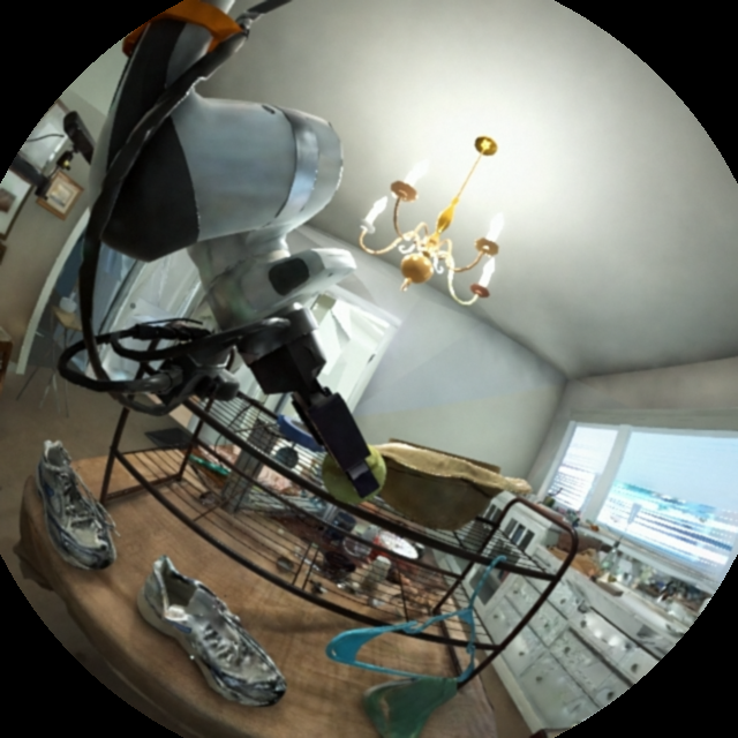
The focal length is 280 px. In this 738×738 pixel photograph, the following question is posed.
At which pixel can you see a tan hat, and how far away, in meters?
(414, 489), 0.387 meters

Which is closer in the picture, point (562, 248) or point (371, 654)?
point (371, 654)

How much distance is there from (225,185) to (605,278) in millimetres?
2030

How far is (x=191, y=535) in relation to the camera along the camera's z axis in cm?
45.6

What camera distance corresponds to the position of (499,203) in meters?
1.357

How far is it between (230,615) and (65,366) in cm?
40.5

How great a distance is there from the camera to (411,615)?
20.50 inches

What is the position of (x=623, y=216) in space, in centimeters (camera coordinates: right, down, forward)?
(126.7, -76.1, 86.2)

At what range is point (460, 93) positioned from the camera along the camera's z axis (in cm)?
80.8

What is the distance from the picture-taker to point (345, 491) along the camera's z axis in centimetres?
24.1

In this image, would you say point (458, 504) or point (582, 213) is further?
point (582, 213)

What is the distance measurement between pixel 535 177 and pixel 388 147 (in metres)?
0.878

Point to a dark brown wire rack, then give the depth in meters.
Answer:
(275, 467), 0.346 meters

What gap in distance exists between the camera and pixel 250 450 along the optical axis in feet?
1.145

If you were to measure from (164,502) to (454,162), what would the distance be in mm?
1827

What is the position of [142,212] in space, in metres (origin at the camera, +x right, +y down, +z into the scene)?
(-0.101, -0.070, 0.084)

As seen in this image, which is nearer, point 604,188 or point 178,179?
point 178,179

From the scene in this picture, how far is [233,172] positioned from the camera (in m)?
0.108

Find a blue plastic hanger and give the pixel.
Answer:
(347, 650)

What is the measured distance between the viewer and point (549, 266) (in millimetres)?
1576
